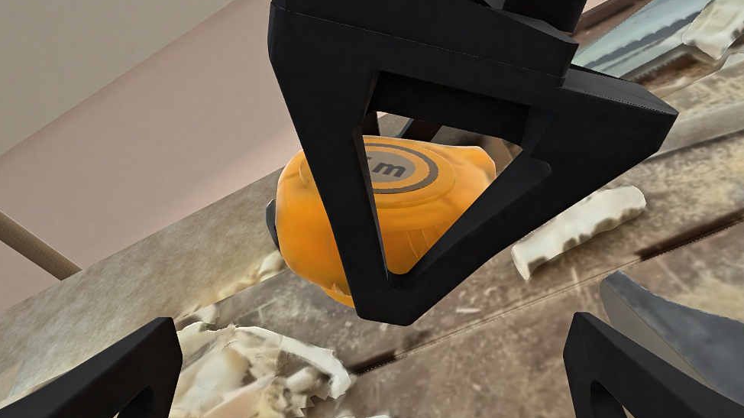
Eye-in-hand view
(1) how far should the hand go to the side and up or down to be in front of the thin curled shaving at <308, 351>
Solution: left by 5.2 cm, then down by 17.9 cm
(2) What left/right and up/down correction puts pixel <569, 27> dead ahead of the jaws?
Solution: right by 4.7 cm, then up by 5.9 cm
(3) Along the gripper's pointing direction, how far is the fingertip plane from the thin curled shaving at <308, 351>?
Solution: 16.3 cm
(4) With 6 cm more along my pointing direction, would I still be short of pixel <569, 27>?
Solution: nope
(5) How far does the camera sit from pixel <665, 329>?
Solution: 20.1 cm
